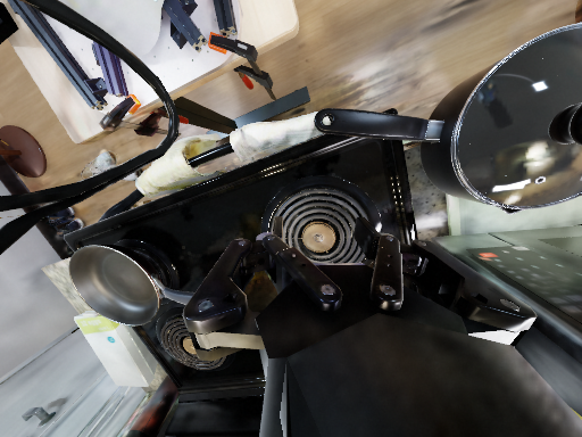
Between the frying pan at x=113, y=280 and the black pot at x=401, y=128, the nearer to the camera turns out to be the black pot.
Depth-wise, the stove burner coil at x=322, y=241 exceeds the surface at x=359, y=266 by 10 in.
Looking through the camera, the surface at x=434, y=224 is about 15 in away.
The estimated distance from the stove burner coil at x=322, y=241 to the black pot at x=401, y=128 is 9 in.
In camera coordinates, the surface at x=450, y=414 has a depth of 1 in.
